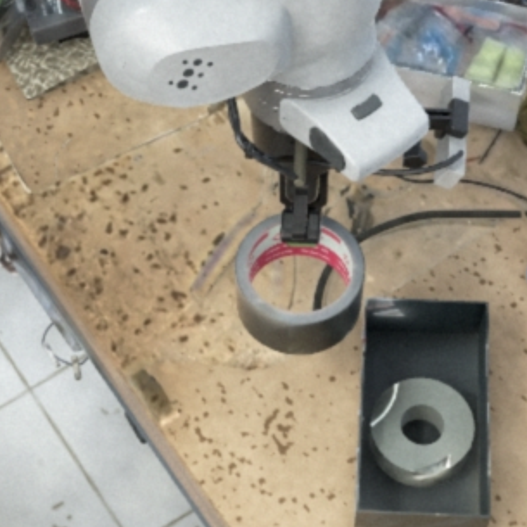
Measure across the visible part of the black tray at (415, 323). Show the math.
True span ≈ 10.1 cm
Edge pixels: (357, 416), (490, 422)
Apparent span = √((490 - 357)² + (422 - 416)²) = 133 px
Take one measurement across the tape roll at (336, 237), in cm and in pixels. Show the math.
True span ≈ 9.6 cm
Edge pixels: (234, 284), (364, 284)
Apparent span = 364 - 234 = 130 px
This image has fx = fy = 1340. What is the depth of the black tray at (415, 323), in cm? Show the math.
Distance = focal length × true span / apparent span = 1340 × 10.1 / 133 = 101.8 cm
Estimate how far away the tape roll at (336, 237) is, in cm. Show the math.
Distance = focal length × true span / apparent span = 1340 × 9.6 / 130 = 99.0 cm
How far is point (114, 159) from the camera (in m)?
1.219
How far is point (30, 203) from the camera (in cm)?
119.6
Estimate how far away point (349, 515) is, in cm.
102.9
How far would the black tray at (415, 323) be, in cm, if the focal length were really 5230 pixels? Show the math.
Distance = focal length × true span / apparent span = 5230 × 10.1 / 133 = 397.2 cm
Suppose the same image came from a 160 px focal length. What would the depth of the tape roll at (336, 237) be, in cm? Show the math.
Distance = focal length × true span / apparent span = 160 × 9.6 / 130 = 11.8 cm
